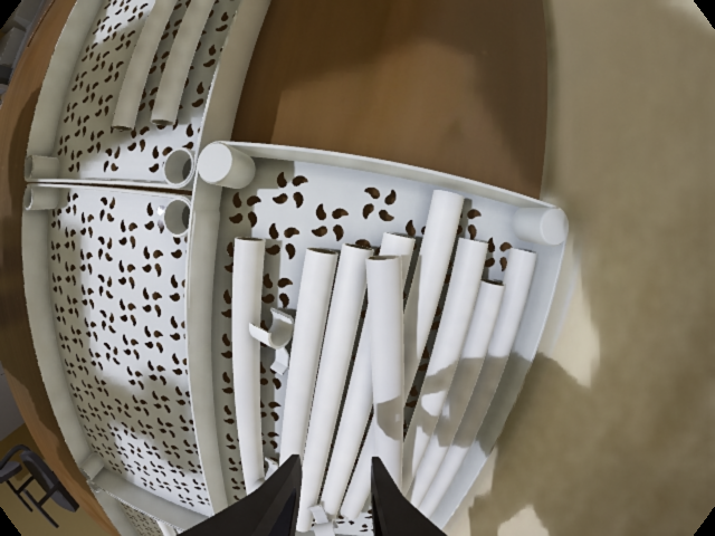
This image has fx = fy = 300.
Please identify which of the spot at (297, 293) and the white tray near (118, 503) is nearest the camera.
The spot at (297, 293)
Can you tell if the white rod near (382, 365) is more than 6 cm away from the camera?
Yes
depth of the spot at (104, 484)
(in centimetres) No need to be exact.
Approx. 19 cm
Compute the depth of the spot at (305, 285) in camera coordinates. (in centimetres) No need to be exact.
Approx. 15 cm
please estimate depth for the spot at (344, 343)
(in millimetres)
Approx. 158 mm
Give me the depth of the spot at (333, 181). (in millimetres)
Approx. 158 mm
